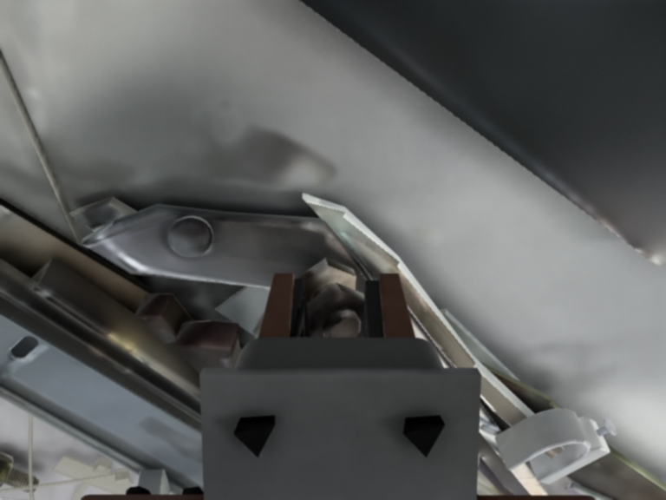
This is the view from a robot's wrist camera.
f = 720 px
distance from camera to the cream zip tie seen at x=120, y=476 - 23.4 centimetres
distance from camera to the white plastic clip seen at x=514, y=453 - 21.1 centimetres
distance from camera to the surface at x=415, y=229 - 19.8 centimetres
